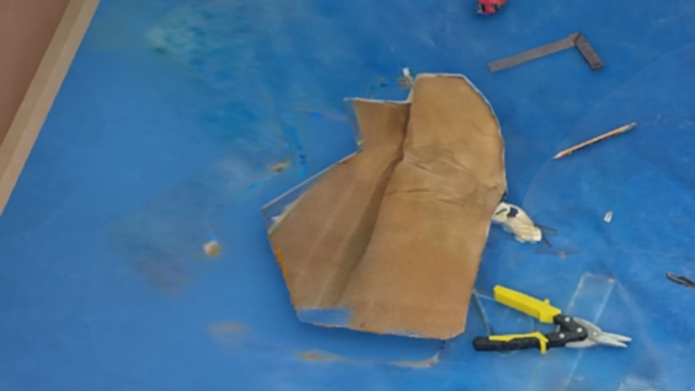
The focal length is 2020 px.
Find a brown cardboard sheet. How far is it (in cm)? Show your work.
Location: (381, 248)
Opposite edges: (288, 191), (495, 211)
Span in the image = √((495 - 288)² + (211 - 191)²) = 208 px
Real span ≈ 36.0 cm
Depth = focal length × real span / span in the image = 2020 × 36.0 / 208 = 349.6 cm
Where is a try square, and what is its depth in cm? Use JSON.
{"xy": [588, 53], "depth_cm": 375.9}
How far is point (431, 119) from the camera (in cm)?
353.9
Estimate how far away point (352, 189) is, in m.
3.471
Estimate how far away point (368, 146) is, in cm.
351.8
